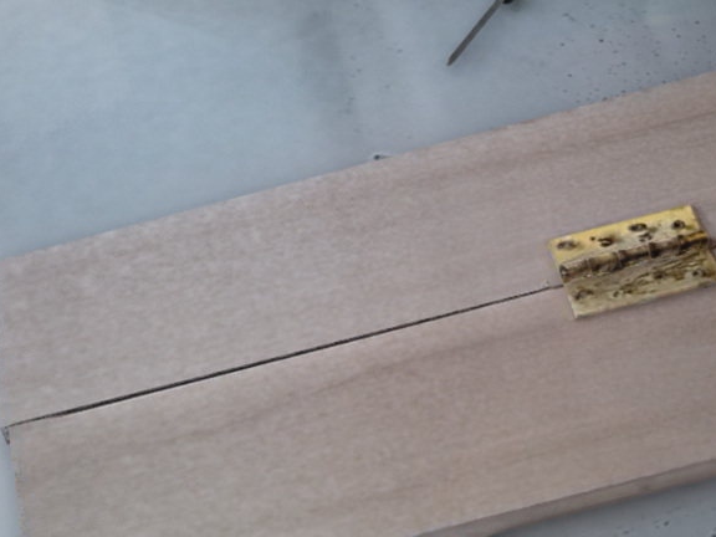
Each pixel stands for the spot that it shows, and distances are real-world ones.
A straight line from the point at 574,368 to the point at 673,102 would be 26cm long.
From the viewpoint of this photo, the point at 413,239 is 134cm away.
From the lens, the point at 673,102 is about 139cm away.
The depth of the point at 154,417 is 127cm.
The distance separating the point at 154,417 and the point at 413,239 is roughly 22cm.
